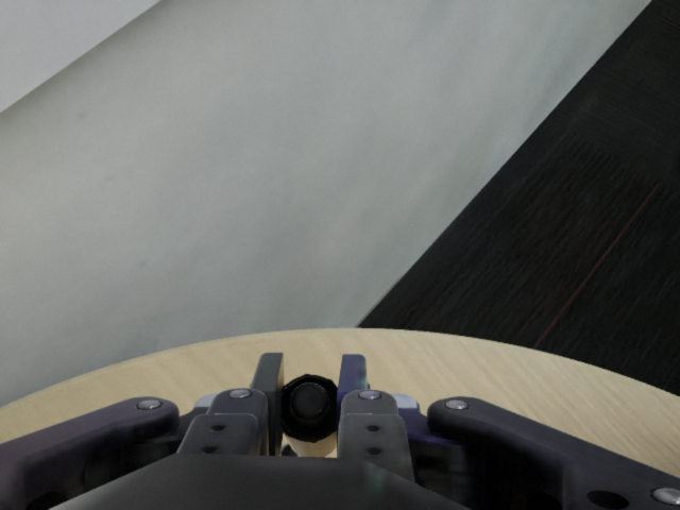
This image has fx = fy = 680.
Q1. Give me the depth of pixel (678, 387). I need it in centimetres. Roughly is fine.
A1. 107

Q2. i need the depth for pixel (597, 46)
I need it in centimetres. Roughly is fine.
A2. 134

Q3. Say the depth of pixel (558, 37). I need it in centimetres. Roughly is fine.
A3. 104

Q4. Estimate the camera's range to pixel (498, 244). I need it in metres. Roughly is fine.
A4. 1.20

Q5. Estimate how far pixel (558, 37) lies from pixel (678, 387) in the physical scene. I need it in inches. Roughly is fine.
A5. 23

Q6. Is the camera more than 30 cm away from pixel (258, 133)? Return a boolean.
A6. True

